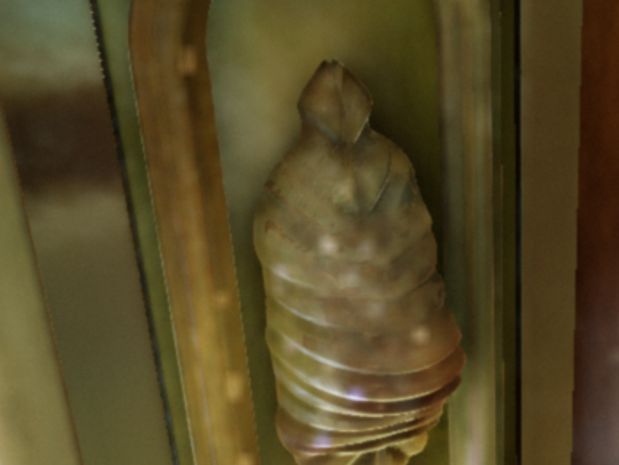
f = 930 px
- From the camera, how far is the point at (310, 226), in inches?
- 6.0 in.
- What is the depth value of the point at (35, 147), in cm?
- 14.0 cm.
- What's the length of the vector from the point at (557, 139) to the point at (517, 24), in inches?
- 1.0 in.
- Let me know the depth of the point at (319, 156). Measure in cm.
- 15.3 cm.
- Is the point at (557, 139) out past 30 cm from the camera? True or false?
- False.
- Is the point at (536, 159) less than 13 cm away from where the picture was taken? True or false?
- False.
